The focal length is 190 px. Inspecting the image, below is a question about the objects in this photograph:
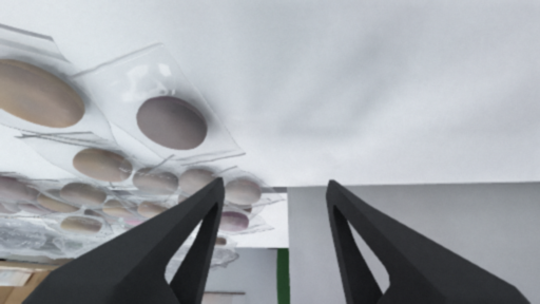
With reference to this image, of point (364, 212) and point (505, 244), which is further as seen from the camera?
point (505, 244)

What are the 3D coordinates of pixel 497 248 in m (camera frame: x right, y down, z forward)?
(0.198, 0.084, 0.166)

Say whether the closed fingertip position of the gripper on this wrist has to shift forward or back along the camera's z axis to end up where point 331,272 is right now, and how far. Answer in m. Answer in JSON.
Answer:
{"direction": "forward", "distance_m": 0.050}

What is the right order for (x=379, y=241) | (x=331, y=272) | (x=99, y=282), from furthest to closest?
1. (x=331, y=272)
2. (x=379, y=241)
3. (x=99, y=282)

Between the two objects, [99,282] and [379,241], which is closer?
[99,282]

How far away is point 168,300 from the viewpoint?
6.1cm

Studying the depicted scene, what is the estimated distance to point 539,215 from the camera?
6.99 inches

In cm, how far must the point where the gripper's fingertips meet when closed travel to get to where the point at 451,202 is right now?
19.7

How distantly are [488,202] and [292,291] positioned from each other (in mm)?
211

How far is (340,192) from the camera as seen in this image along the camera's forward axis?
0.308 feet

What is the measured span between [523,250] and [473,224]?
0.117ft

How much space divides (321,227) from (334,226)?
0.096m

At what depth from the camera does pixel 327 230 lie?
18.7cm

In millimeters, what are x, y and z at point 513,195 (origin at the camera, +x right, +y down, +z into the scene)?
(242, 44, 190)

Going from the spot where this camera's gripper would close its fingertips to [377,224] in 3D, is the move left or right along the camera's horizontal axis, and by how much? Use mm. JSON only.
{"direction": "right", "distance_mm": 34}

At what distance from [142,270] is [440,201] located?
252 mm

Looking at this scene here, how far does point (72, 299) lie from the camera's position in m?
0.039

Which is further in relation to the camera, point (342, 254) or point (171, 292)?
point (342, 254)

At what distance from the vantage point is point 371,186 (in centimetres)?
20.8

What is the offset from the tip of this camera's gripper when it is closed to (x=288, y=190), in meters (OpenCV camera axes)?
(0.018, 0.022, 0.097)

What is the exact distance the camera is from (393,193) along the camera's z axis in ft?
0.662

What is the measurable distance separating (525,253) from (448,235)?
0.184 ft

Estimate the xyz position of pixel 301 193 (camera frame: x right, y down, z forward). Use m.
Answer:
(0.034, 0.046, 0.211)

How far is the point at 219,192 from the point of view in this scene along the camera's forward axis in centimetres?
10.9

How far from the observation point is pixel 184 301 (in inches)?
3.21

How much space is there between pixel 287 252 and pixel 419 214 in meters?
0.998

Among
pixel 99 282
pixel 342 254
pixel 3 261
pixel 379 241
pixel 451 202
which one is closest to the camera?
pixel 99 282
